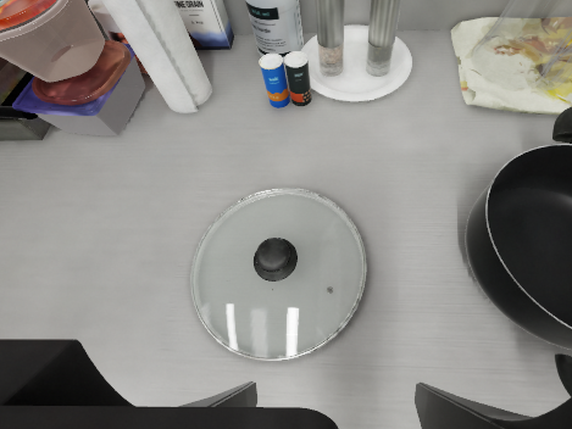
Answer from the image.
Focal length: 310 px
depth of the spot at 226,385	15.7 inches
lens-to-spot at 118,204 distance	21.4 inches
distance from camera to the glass lid near 253,296	16.1 inches
the food container near 133,78 vs the spot at 189,299 closest	The spot at 189,299
nearer item, the spray bottle near 267,22 vs the clear cup near 534,29	The clear cup
camera range gap the spot at 145,296 over the spot at 387,394	4.1 inches
